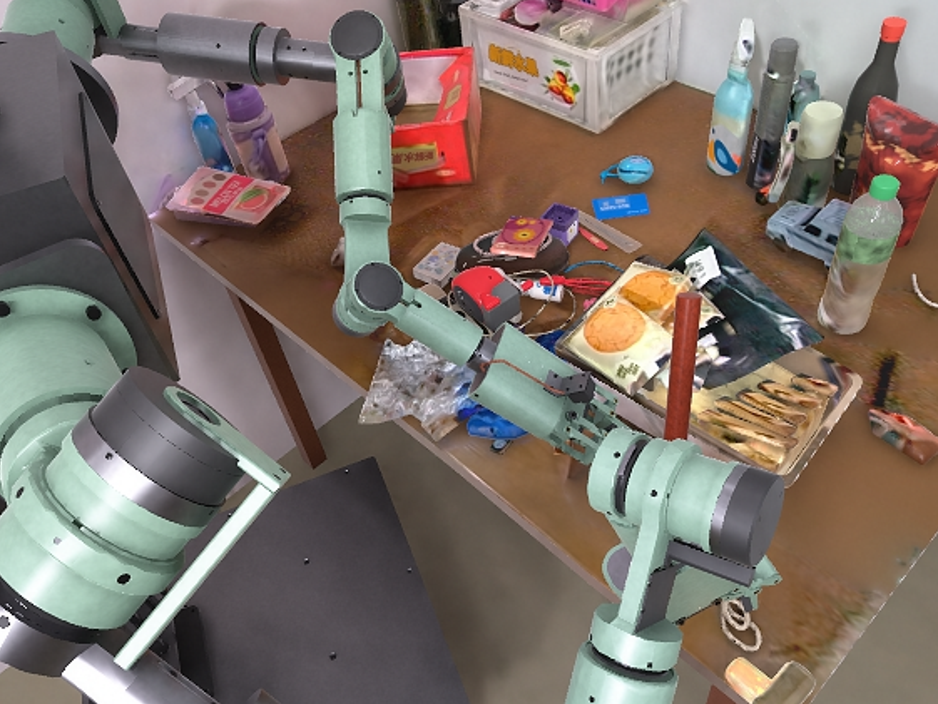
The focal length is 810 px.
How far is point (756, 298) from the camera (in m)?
0.990
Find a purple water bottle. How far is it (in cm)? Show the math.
Position in the image: (241, 104)
Edge pixels: (230, 140), (275, 125)
Span in pixels = sqrt((275 - 230)^2 + (140 - 125)^2) = 47 px
Physical span: about 8.3 cm
Distance from the camera = focal length * physical span / span in pixels = 810 * 8.3 / 47 = 143.0 cm
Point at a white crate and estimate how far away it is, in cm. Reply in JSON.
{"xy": [622, 64], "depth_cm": 142.2}
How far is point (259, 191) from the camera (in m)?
1.389
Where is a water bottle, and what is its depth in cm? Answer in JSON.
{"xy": [843, 306], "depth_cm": 105.1}
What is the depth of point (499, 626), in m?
1.688
